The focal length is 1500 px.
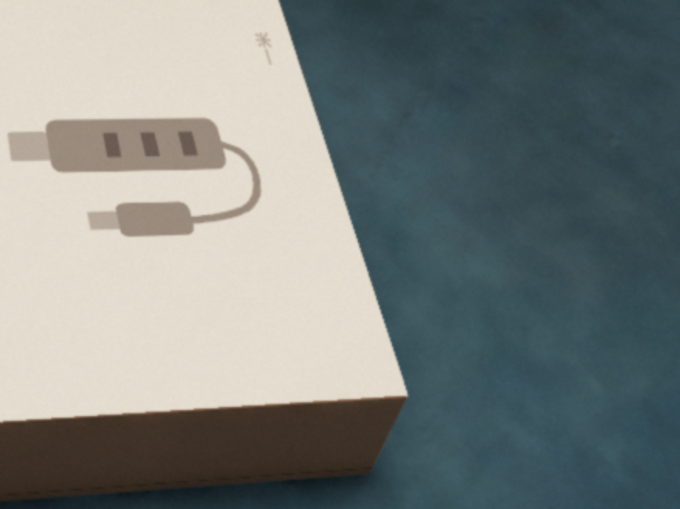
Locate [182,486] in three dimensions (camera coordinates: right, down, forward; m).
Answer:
(-0.054, 0.079, 0.505)

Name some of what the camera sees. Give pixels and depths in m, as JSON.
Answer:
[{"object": "white product box", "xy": [195, 243], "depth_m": 0.514}]

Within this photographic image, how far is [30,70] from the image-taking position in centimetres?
54.9

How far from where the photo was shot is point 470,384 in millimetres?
567

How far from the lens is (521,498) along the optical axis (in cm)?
53.9

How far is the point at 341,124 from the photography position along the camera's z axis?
642mm

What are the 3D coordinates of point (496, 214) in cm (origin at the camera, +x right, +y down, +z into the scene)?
(6.4, -1.6, 62.9)

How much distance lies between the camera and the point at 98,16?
0.58 m

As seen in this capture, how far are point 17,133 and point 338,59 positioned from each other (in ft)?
0.61

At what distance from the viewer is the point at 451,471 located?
0.54 m

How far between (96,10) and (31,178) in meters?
0.09

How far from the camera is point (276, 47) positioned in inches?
23.19

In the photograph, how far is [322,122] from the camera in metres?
0.64

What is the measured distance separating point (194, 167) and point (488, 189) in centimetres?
15.2

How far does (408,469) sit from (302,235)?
92 millimetres
